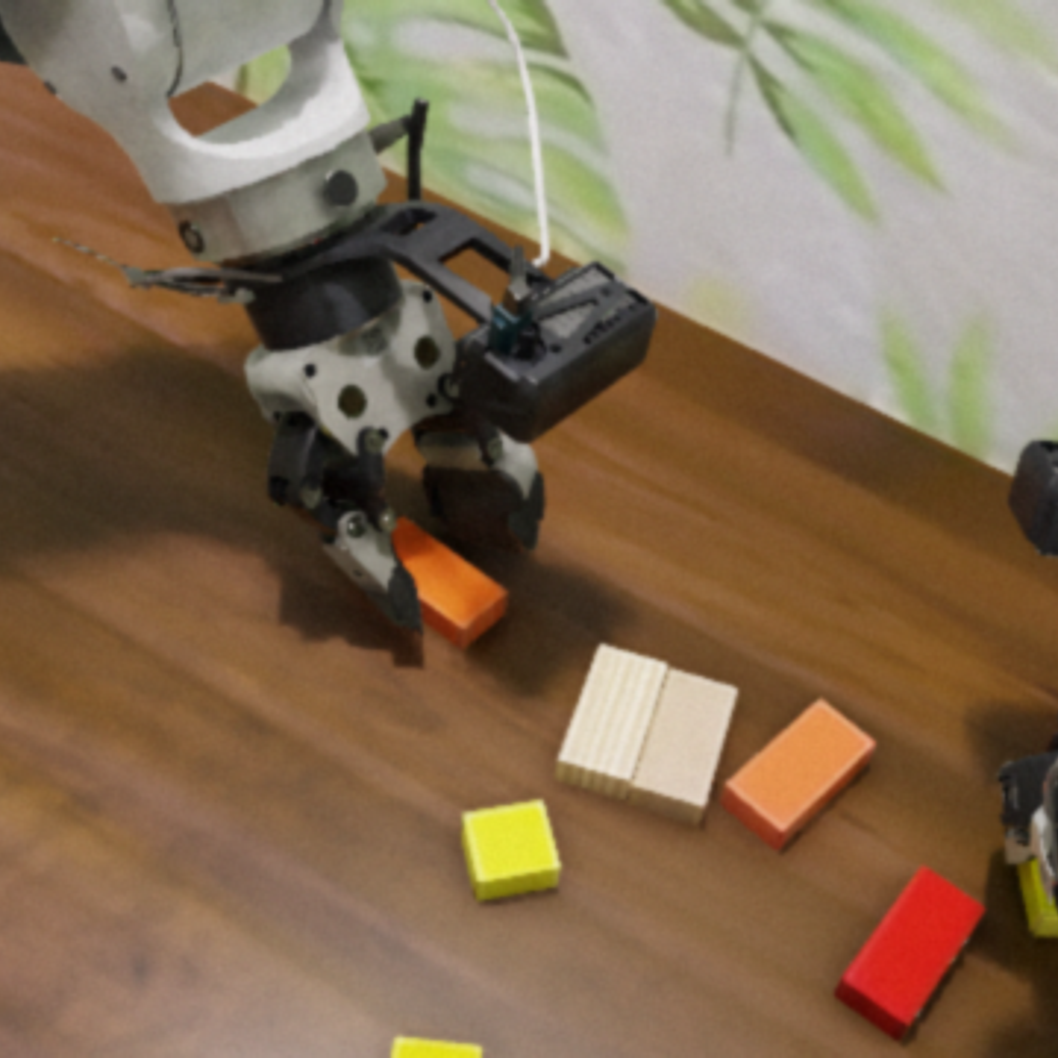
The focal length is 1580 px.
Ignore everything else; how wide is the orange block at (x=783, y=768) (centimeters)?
3.2 centimetres.
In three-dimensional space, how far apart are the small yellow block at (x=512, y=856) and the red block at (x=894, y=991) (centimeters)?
14.5 centimetres.
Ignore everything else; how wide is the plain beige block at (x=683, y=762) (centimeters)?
3.0 centimetres.
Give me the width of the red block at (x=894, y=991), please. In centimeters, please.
2.8 centimetres.
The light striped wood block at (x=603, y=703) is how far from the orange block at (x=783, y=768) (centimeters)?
7.5 centimetres.
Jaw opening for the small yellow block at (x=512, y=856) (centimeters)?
3.3 centimetres.
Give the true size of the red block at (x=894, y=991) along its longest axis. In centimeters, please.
6.2 centimetres.
